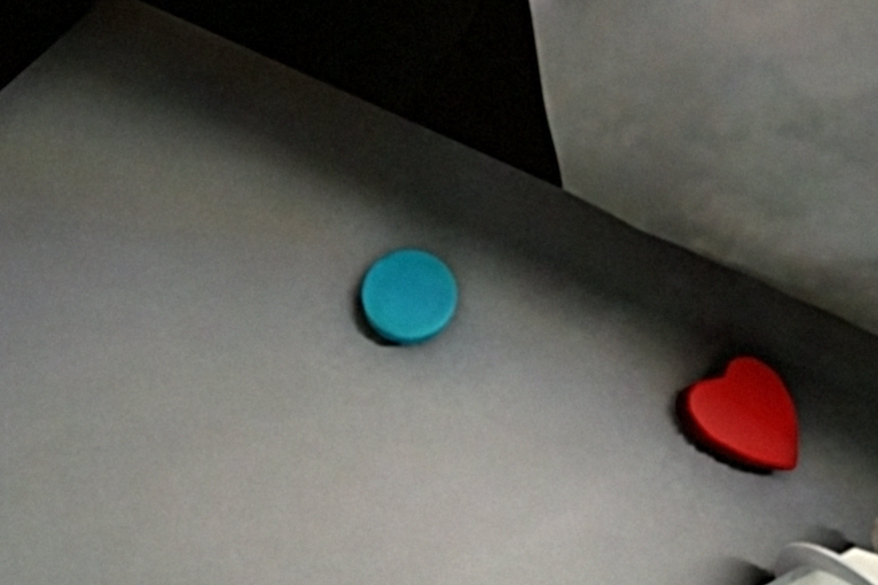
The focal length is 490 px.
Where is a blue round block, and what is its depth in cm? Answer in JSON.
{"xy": [398, 312], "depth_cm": 27.5}
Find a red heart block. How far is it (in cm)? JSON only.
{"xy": [763, 433], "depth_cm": 25.5}
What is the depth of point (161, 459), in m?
0.255
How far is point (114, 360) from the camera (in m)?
0.274
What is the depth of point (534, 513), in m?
0.250
